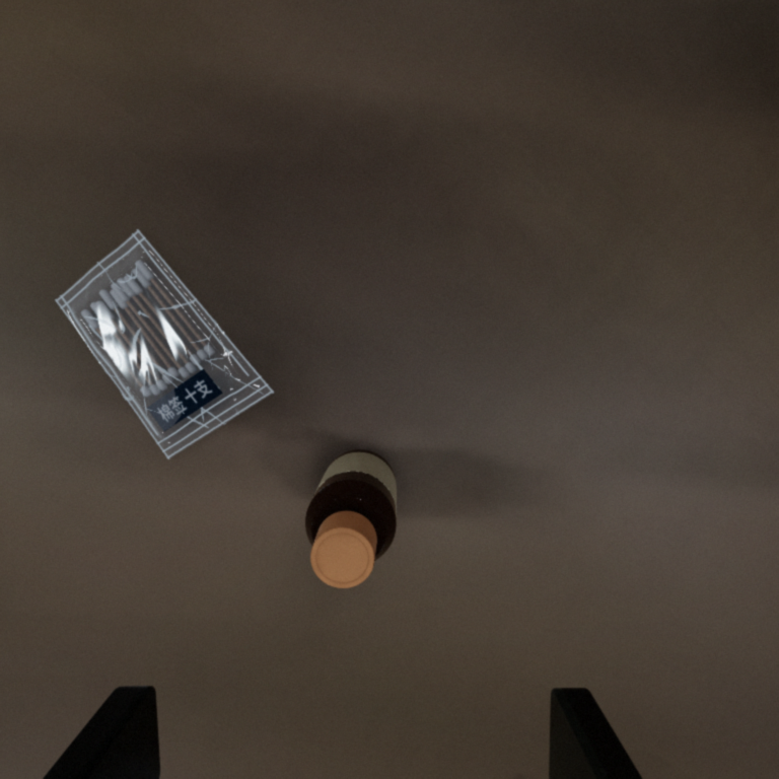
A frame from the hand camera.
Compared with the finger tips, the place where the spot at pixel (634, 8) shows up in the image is higher.
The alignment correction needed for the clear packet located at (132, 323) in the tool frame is 14.0 centimetres left and 9.0 centimetres up.
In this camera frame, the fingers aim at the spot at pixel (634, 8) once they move up.
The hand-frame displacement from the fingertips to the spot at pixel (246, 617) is 8.5 centimetres left, 9.8 centimetres down and 17.0 centimetres forward.
